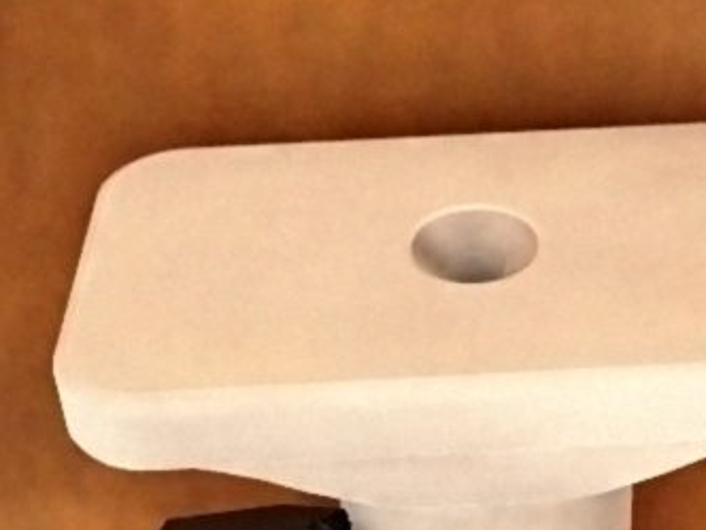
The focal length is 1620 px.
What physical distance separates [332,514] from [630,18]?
3.7 centimetres

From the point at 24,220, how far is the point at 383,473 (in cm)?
3.8

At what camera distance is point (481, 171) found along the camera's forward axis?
0.102 metres

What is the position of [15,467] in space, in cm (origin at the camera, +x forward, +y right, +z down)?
(12.8, -2.6, 1.6)

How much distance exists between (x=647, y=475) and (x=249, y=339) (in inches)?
0.92

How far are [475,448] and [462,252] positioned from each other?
1.5cm

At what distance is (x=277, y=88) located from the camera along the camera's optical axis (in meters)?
0.109

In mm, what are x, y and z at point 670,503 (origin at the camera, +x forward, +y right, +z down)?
(124, 25, 19)

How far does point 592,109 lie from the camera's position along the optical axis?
107 mm

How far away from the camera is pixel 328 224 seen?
0.099 metres

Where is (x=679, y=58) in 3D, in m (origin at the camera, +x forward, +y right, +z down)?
(0.105, 0.021, -0.014)

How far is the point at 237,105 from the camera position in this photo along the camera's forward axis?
0.359ft

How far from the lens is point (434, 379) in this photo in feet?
0.283

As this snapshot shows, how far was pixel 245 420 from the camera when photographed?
0.087m

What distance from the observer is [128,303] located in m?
0.094

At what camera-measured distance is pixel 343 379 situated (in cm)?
8.7

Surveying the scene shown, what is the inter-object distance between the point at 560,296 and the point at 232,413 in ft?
0.064
